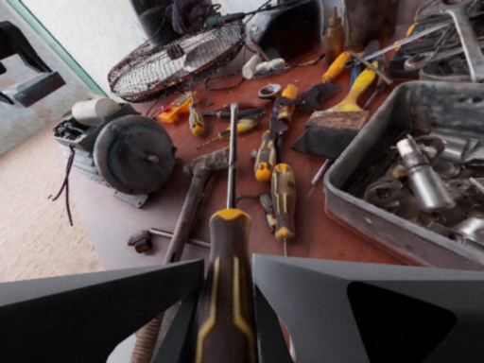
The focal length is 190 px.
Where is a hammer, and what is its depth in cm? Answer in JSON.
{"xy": [198, 164], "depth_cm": 26.8}
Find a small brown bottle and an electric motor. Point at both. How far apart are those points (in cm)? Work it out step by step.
Small brown bottle: at (334, 48), depth ≈ 35.9 cm
Electric motor: at (142, 144), depth ≈ 24.7 cm
Offset across the image ≈ 37.2 cm
Depth offset = 35.9 - 24.7 = 11.2 cm
Distance = √(offset across the image² + depth offset²) = √(37.2² + 11.2²) = 38.8 cm
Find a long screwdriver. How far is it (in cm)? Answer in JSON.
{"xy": [236, 320], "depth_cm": 6.2}
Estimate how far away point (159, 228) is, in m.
0.26
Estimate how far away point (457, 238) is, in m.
0.13
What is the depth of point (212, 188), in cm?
27.2
